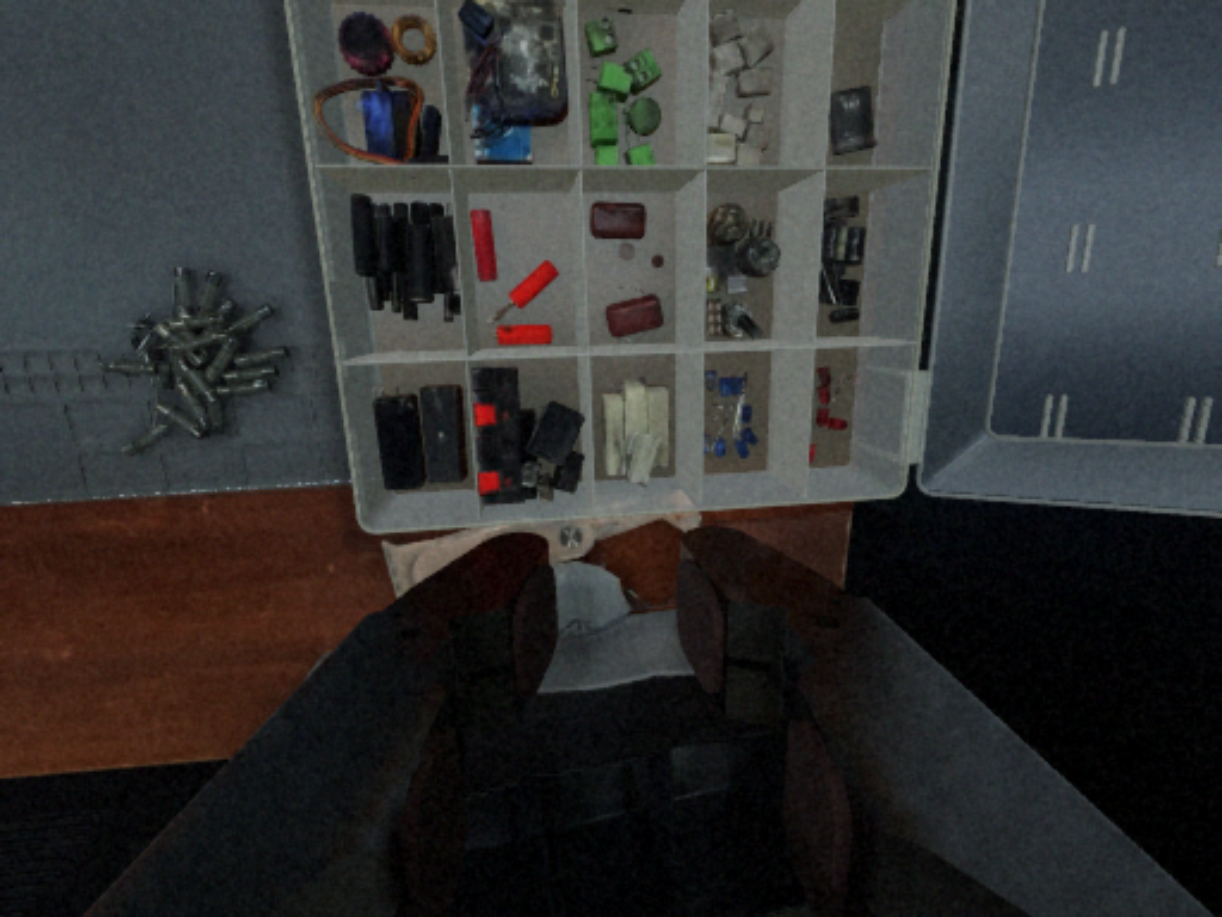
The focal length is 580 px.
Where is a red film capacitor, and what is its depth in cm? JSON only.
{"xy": [650, 306], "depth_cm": 24.9}
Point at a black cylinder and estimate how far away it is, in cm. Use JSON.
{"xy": [392, 225], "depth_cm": 22.4}
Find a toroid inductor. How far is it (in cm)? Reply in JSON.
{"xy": [409, 20], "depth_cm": 21.3}
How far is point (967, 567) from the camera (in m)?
0.827
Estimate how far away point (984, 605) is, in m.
0.717
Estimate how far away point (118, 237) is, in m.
0.227
